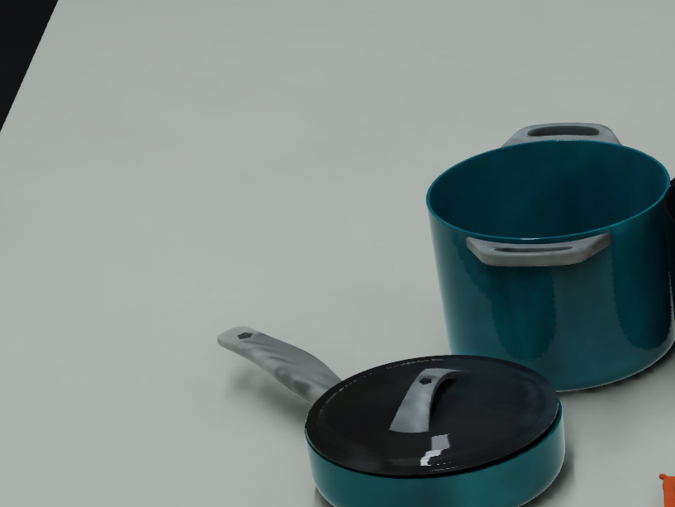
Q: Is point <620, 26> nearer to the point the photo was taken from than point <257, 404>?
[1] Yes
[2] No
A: 2
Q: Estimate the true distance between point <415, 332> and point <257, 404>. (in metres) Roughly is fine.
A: 0.1 metres
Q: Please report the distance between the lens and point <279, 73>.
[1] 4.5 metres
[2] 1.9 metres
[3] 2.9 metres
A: 2
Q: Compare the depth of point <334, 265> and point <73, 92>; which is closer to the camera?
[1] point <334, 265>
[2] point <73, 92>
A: 1
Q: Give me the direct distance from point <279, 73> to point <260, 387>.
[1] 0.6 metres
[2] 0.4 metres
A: 2
